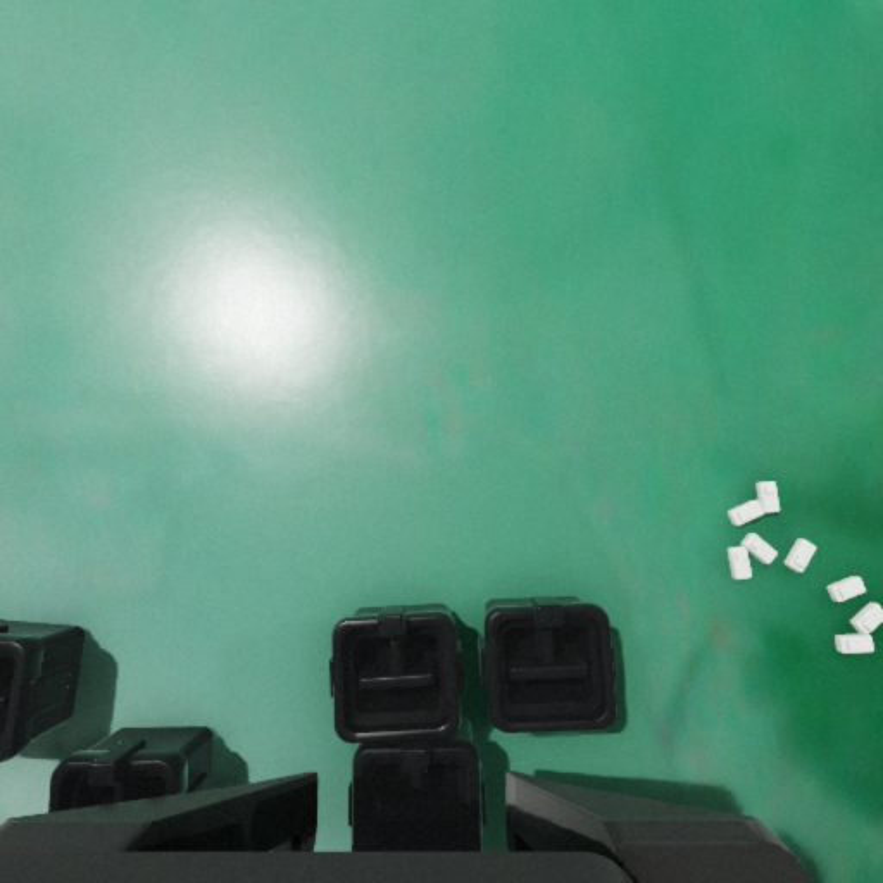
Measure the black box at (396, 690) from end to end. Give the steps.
True span: about 3.1 cm
Edge pixels: (392, 605), (399, 741)
Span in the image = sqrt((399 - 392)^2 + (741 - 605)^2) = 136 px
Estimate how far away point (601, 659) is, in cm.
12.9
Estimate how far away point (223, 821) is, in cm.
7.5
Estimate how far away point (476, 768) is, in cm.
12.5
